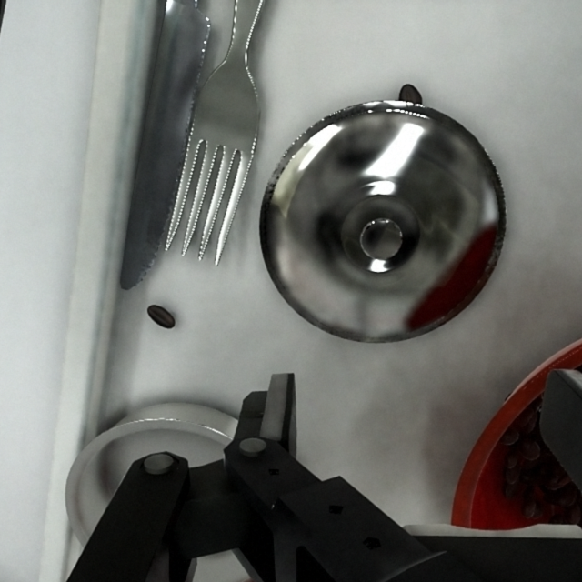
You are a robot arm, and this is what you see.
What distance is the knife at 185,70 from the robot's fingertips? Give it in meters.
0.136 meters
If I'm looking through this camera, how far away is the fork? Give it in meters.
0.209 meters
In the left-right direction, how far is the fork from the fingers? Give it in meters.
Left 0.061 meters
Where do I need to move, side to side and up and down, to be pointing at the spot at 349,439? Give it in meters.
Left 0.010 meters, down 0.062 meters
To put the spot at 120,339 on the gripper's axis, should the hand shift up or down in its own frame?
Down
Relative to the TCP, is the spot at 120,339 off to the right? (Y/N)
N
